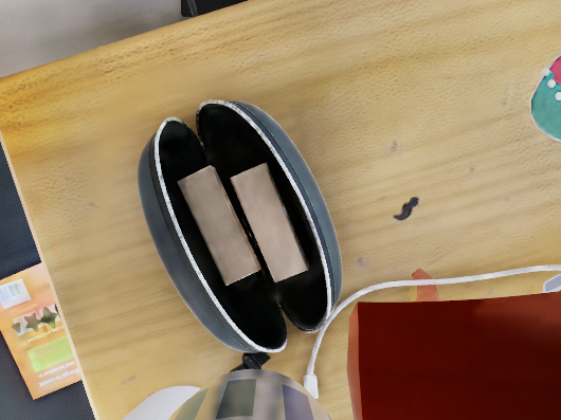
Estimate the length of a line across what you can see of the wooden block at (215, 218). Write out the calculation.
Actual size: about 7.5 cm
Opposite edges: (194, 172), (243, 277)
Apparent size = sqrt((243 - 194)^2 + (277 - 172)^2) = 116 px
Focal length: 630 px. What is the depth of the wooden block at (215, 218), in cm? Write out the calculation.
Depth = focal length * actual size / apparent size = 630 * 7.5 / 116 = 40.7 cm
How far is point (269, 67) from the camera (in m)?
0.43
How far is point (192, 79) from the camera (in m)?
0.43
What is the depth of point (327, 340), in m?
0.45
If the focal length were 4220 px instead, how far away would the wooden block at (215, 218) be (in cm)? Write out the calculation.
Depth = focal length * actual size / apparent size = 4220 * 7.5 / 116 = 272.8 cm
